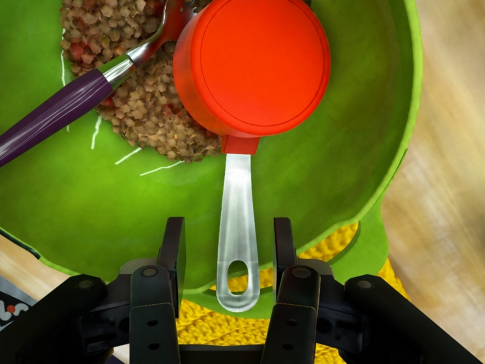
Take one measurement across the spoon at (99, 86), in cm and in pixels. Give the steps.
True size ~ 1.3 cm
Edges: (87, 71), (107, 96)
Size in the image = sqrt((107 - 87)**2 + (96 - 71)**2) = 32 px
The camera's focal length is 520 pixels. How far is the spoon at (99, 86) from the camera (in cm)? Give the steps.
Distance = focal length * true size / size in the image = 520 * 1.3 / 32 = 21.1 cm
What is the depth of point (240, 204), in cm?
23.5
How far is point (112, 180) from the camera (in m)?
0.267
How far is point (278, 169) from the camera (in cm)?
26.1
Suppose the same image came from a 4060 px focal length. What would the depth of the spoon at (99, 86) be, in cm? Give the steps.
Distance = focal length * true size / size in the image = 4060 * 1.3 / 32 = 164.9 cm
